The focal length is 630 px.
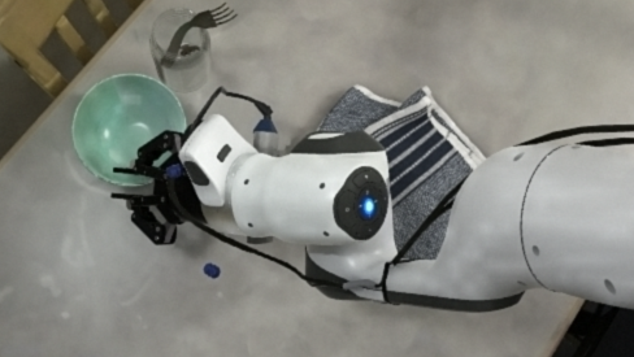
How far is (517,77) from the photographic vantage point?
95.6 centimetres

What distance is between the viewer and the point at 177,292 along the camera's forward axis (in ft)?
2.734

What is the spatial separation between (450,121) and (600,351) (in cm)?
35.6

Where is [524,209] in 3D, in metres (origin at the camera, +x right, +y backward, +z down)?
(0.143, -0.465, 0.020)

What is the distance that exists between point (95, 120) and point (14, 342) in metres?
0.306

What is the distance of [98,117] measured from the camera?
2.714 ft

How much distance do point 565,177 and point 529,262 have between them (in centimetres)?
6.7

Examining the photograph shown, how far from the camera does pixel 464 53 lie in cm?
95.1

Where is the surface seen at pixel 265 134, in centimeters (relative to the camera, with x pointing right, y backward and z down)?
(-6.3, -73.8, -5.3)

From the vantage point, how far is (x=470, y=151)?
90.4cm

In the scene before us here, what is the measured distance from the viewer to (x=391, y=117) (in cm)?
85.8

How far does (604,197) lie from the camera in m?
0.429

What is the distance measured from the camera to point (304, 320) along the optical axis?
852 mm

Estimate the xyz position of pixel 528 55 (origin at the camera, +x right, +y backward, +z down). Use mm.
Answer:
(308, -965, -186)

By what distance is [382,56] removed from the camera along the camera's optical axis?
0.932 metres
